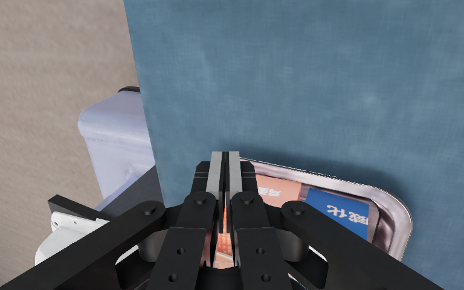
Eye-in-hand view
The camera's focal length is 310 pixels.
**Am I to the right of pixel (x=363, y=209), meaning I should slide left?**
No

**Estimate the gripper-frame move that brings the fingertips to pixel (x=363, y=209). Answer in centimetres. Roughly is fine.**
11 cm right, 8 cm down and 7 cm forward

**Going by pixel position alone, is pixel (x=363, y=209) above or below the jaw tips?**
Below

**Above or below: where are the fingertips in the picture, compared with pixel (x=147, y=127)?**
Below

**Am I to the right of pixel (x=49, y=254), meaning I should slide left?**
Yes

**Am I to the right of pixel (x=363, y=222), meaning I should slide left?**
No

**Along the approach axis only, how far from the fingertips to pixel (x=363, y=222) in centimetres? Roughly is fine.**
Around 6 cm

